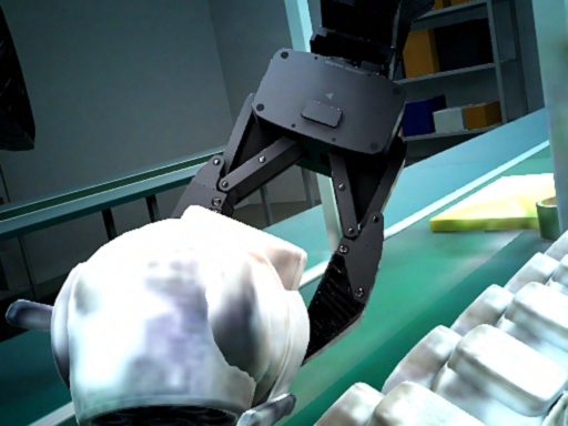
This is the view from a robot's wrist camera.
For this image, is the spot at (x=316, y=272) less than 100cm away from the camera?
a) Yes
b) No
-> b
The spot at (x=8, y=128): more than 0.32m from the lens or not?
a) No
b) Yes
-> a
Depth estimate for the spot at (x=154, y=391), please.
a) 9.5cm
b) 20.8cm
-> b
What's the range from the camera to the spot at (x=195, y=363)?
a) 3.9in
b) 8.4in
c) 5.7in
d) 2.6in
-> b
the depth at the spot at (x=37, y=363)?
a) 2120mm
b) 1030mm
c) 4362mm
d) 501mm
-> b
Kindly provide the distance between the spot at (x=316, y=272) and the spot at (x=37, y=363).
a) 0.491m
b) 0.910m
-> a
